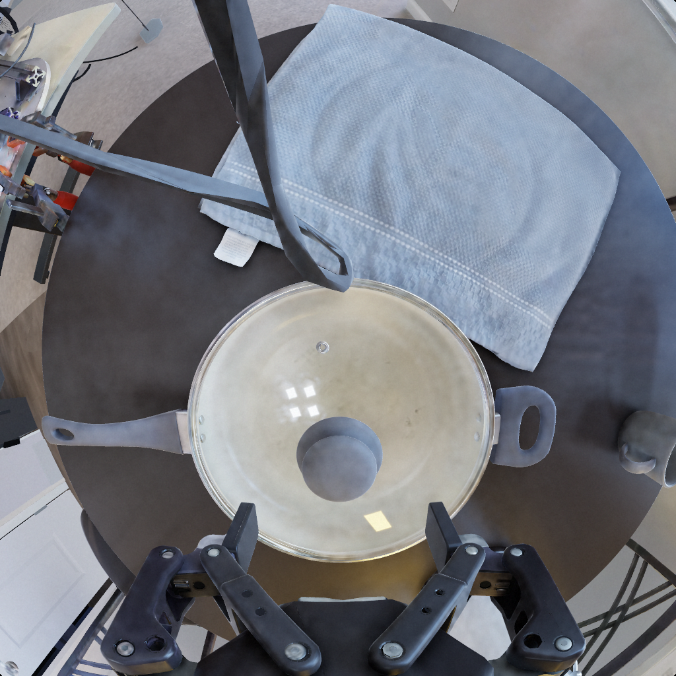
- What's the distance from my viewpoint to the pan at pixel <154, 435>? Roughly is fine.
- I'd estimate 0.27 metres.
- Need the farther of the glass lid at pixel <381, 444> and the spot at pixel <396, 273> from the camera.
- The spot at pixel <396, 273> sits farther back.
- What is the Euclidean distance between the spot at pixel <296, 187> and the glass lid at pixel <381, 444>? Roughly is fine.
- ~0.25 metres
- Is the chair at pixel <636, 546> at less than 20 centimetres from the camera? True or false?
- False
